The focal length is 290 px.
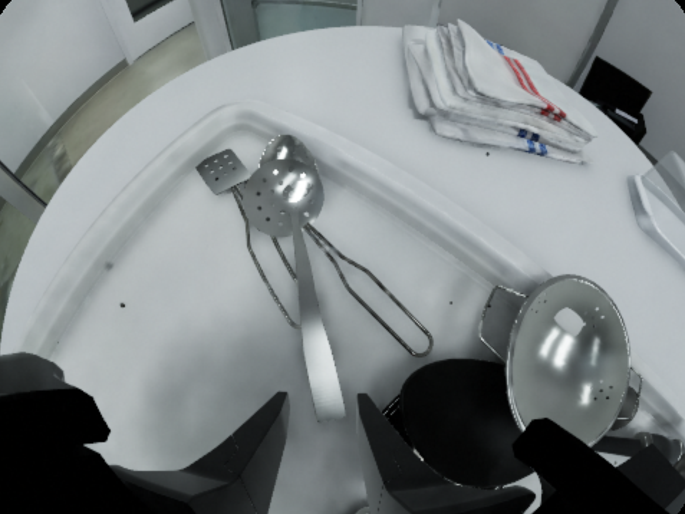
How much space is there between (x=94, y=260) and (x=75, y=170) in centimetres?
17.2

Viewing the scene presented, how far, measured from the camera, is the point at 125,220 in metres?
0.165

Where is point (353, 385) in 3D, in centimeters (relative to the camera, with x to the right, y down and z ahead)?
(0.6, 6.8, 14.3)

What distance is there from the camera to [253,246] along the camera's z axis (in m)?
0.174

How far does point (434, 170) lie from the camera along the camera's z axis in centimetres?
20.7

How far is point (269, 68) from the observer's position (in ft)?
0.876

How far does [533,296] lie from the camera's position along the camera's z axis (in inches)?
4.81

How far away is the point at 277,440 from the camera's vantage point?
0.089 meters

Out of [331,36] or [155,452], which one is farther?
[331,36]

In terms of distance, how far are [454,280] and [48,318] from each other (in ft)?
0.940

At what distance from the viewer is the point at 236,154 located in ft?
0.667

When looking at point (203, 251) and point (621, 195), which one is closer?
point (203, 251)

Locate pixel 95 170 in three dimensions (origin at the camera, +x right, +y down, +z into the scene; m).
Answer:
(-0.256, -0.090, 0.214)

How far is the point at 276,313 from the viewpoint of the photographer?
158mm

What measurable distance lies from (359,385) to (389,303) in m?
0.049

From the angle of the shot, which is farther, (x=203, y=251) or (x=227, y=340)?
(x=203, y=251)

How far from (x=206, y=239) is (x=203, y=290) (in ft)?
0.115
